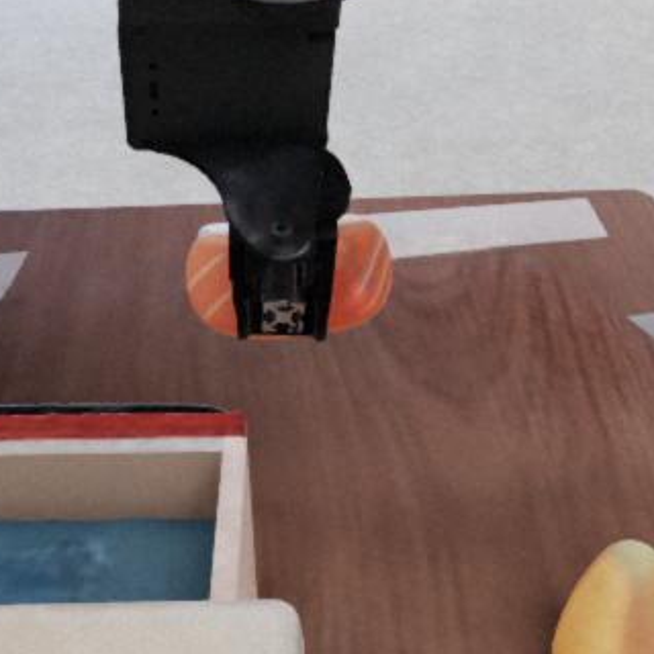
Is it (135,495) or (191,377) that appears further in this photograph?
(191,377)

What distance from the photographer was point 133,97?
0.860 ft

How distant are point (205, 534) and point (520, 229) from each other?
28.4cm

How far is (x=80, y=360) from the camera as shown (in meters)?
0.45

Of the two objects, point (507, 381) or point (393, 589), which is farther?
point (507, 381)

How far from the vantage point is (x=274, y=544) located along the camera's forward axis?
0.37 m

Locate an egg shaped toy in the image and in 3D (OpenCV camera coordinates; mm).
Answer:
[616, 610], at (76, 74, 306)

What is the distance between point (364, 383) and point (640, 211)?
0.18 m

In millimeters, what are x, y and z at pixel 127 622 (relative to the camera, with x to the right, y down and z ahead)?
(-38, 56, 221)

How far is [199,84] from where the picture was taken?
0.26 meters

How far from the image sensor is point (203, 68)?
0.26 meters

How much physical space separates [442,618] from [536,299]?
0.574 feet

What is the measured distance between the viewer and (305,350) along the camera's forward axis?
0.45 metres

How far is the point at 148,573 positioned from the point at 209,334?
0.19 meters

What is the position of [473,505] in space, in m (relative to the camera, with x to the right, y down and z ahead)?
(0.048, 0.059, 0.384)

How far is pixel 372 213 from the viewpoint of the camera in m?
0.54

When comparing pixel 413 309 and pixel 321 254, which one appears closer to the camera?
pixel 321 254

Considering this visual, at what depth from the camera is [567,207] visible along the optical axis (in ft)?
1.78

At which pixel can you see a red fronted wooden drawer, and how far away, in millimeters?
[107,471], 284 millimeters
